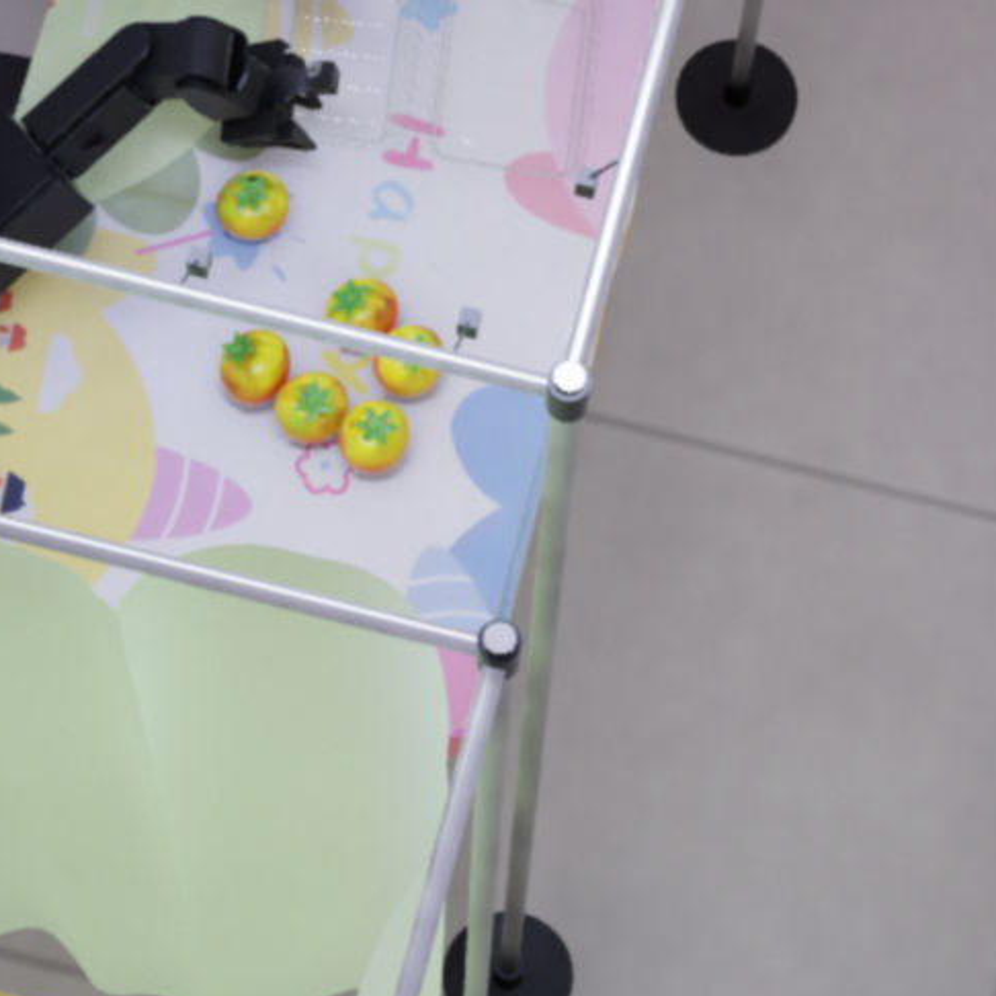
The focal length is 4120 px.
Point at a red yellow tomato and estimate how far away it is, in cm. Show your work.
Position in the image: (265, 361)
Edge pixels: (255, 330), (255, 405)
Size in the image = 405 - 330 = 75 px
Physical size: about 7.4 cm
Distance from the camera = focal length * physical size / size in the image = 4120 * 7.4 / 75 = 406.5 cm
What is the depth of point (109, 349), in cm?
413.2
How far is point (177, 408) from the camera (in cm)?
411.8
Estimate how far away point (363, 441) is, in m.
4.05
